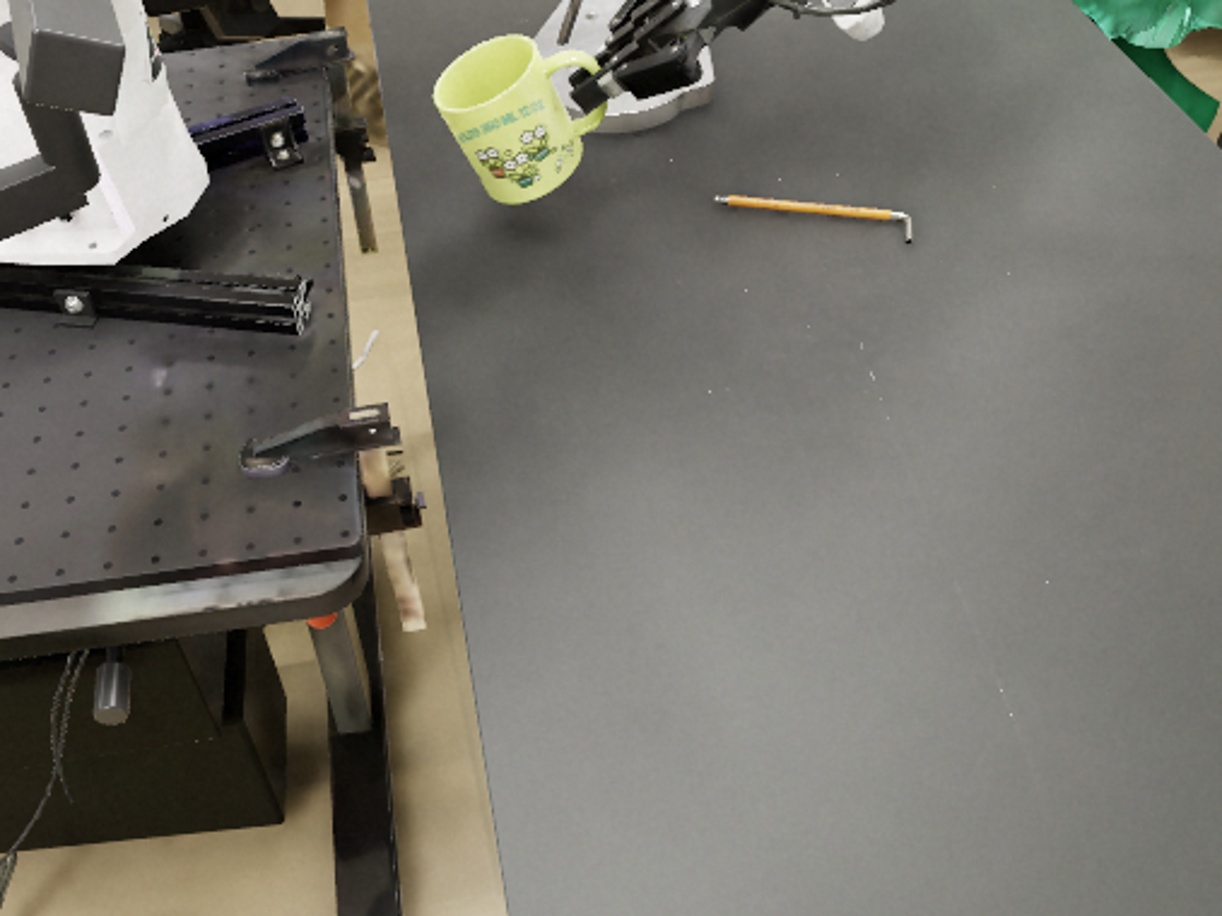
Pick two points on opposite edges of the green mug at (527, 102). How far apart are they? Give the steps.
True size ≈ 12.2 cm
Edge pixels: (489, 39), (571, 175)
Size in pixels = √((571 − 489)² + (175 − 39)²) = 159 px
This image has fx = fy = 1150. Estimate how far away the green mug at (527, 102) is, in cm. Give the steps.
Distance = focal length × true size ÷ size in pixels = 1150 × 12.2 ÷ 159 = 88.2 cm
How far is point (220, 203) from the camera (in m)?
0.97
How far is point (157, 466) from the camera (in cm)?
77.5
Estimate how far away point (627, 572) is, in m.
0.73
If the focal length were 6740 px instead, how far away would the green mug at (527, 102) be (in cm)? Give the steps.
Distance = focal length × true size ÷ size in pixels = 6740 × 12.2 ÷ 159 = 517.2 cm
